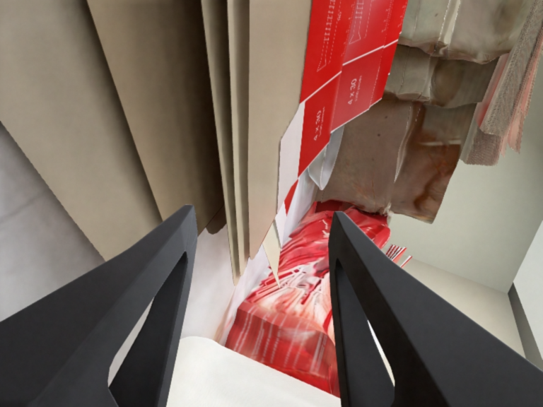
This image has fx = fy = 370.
(1) Need depth of the flat carton seen at (285, 56) from the camera.
Solution: 0.220 m
(2) What's the range from the camera to point (17, 200)?
Solution: 0.138 m
(3) How far is point (191, 189) away from point (278, 223)?
Solution: 0.207 m
(4) Which sits in front relative to the camera, point (374, 316) or point (34, 256)?
Solution: Point (374, 316)
(5) How far is point (278, 223) from me, looking through this camera?
Solution: 0.405 m
(6) Depth of point (81, 257) from the viewer?
Solution: 0.178 m
(7) Depth ordering question: point (191, 189) in front of point (389, 5) relative to the camera?
Solution: Yes
(8) What's the distance between the flat carton seen at (285, 56) and point (374, 316)?
Solution: 0.185 m
